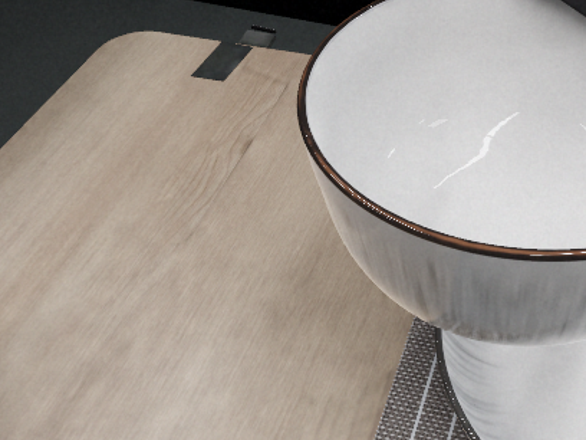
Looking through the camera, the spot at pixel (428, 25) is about 25.9 cm away.
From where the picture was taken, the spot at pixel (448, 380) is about 28.3 cm away.
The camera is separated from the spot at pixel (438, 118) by 27.3 cm.
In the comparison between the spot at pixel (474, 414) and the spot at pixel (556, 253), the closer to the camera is the spot at pixel (556, 253).
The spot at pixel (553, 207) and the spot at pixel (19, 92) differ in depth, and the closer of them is the spot at pixel (553, 207).
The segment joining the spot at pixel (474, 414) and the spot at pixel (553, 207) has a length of 7.7 cm.
